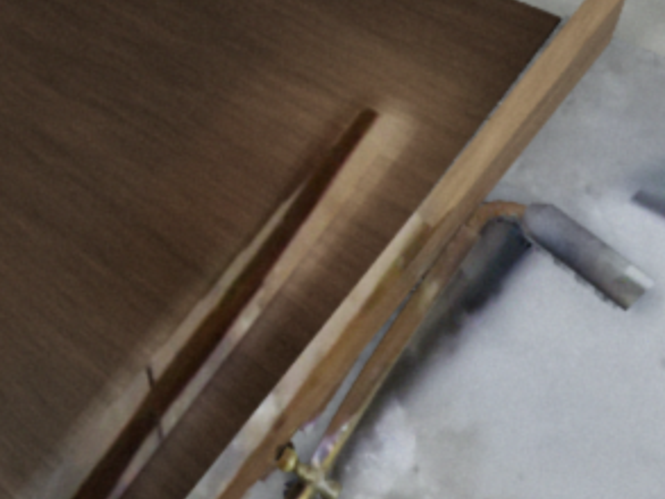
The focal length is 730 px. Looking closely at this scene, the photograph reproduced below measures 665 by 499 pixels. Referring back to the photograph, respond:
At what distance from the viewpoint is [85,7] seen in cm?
53.9

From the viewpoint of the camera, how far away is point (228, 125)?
484mm

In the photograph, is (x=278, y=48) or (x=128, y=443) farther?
(x=278, y=48)

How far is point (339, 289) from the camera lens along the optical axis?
43.5 cm

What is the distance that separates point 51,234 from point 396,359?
24.2cm

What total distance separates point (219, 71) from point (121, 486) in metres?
0.280

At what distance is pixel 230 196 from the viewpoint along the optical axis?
1.528ft

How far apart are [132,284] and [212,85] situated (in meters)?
0.151

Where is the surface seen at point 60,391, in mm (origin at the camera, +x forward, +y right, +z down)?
(433, -168, 88)

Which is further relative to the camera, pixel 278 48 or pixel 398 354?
pixel 278 48

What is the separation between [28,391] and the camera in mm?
436

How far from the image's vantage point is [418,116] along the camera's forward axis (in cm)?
46.8

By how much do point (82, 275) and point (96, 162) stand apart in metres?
0.083

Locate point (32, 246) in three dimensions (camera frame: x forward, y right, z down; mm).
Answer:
(472, -203, -2)

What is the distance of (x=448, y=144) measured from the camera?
0.459m

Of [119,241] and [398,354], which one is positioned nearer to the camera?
[398,354]

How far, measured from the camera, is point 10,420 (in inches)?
16.95

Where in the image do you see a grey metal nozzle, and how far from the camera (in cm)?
(543,218), 41.3 cm
